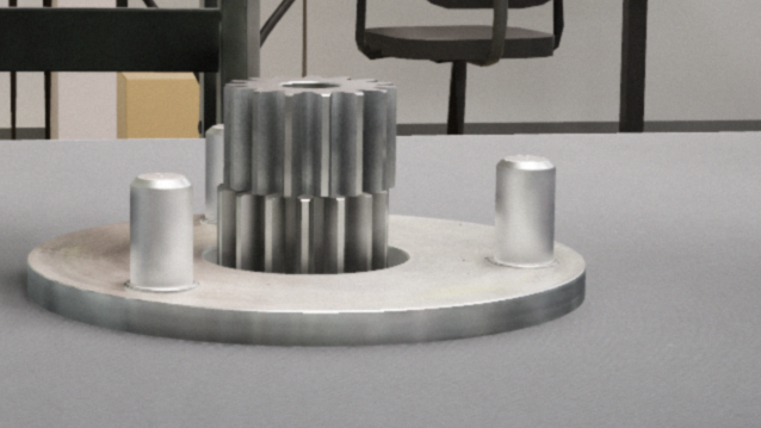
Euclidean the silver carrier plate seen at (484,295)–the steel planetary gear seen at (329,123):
57 mm
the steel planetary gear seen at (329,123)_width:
42 mm
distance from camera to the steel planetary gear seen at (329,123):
546 mm
